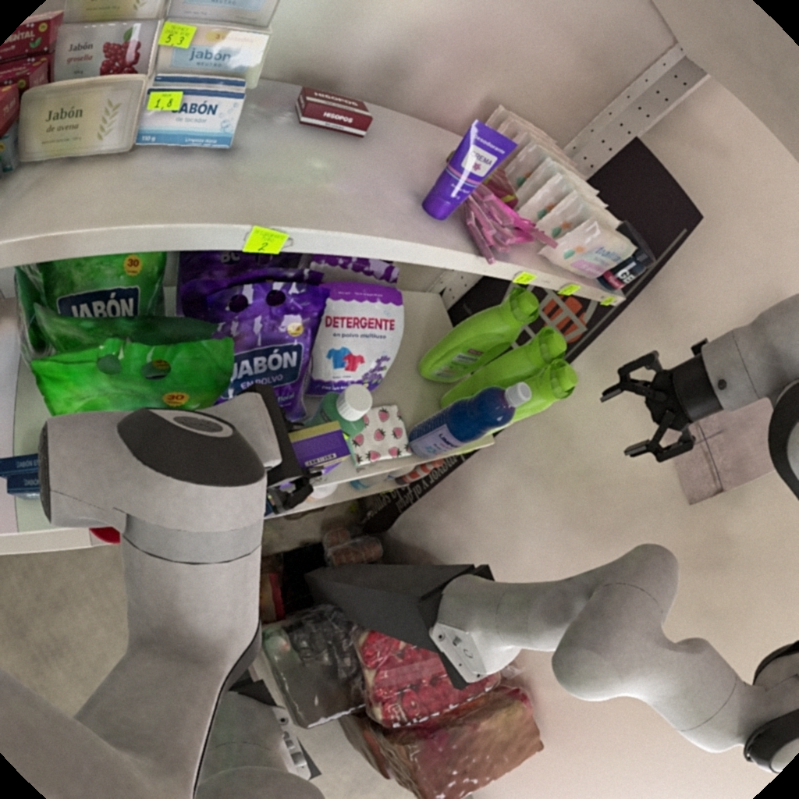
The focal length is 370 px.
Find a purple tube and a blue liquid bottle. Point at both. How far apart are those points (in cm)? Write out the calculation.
Purple tube: pixel (486, 155), depth ~ 26.0 cm
Blue liquid bottle: pixel (431, 443), depth ~ 65.5 cm
Difference across the image ~ 28.8 cm
Depth difference = 65.5 - 26.0 = 39.5 cm
Straight-line distance = sqrt(difference across the image**2 + depth difference**2) = sqrt(28.8**2 + 39.5**2) = 48.9 cm
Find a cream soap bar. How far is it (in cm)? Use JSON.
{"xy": [102, 109], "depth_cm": 13.8}
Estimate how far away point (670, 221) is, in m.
0.48
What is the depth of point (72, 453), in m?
0.15
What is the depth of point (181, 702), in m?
0.11
